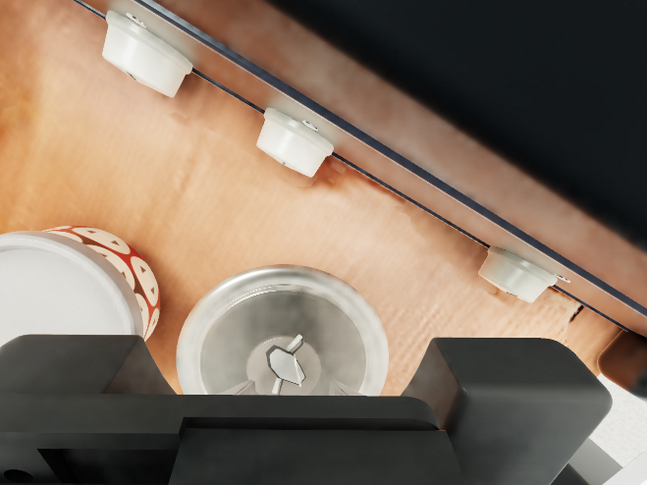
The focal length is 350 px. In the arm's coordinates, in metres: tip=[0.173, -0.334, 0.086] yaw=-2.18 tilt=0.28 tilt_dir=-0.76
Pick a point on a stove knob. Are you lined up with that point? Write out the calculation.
Stove knob: at (138, 63)
Going straight down, the gripper lands at: (291, 378)
Offset right in the picture ~ -0.045 m
Offset up in the picture ~ 0.124 m
Picture right, in the arm's axes = (cos(yaw), sin(yaw)) = (cos(-2.18), sin(-2.18)) = (-0.572, -0.820)
Picture up, in the arm's axes = (-sin(yaw), cos(yaw)) = (0.820, -0.572)
Move = offset right * picture right + offset up * picture up = -0.045 * (-0.572, -0.820) + 0.124 * (0.820, -0.572) = (0.127, -0.034) m
Goal = tip + move = (0.173, -0.334) + (0.127, -0.034) = (0.300, -0.368) m
Length of the move = sqrt(0.127**2 + (-0.034)**2) = 0.131 m
Lined up (within 0.02 m)? 0.131 >= 0.02, so no
